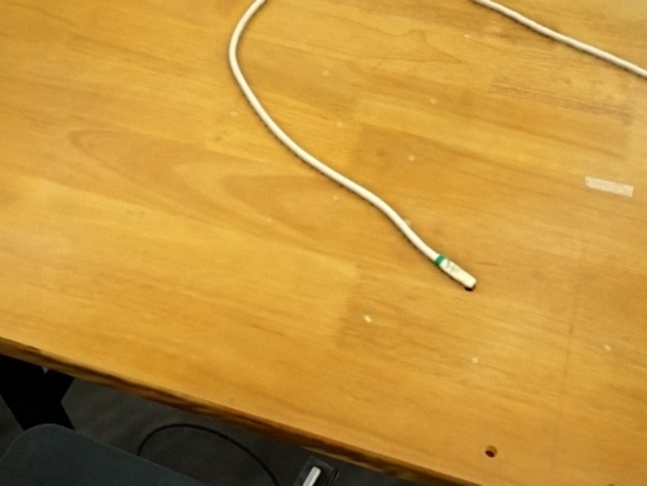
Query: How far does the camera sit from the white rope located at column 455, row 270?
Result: 59.9 cm
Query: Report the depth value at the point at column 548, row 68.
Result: 75.8 cm
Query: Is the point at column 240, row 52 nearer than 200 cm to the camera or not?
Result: yes
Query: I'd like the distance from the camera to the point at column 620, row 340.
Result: 57.3 cm
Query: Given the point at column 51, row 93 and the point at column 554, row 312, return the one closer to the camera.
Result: the point at column 554, row 312
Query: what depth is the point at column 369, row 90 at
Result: 73.1 cm
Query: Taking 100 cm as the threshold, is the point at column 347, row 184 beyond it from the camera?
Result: no
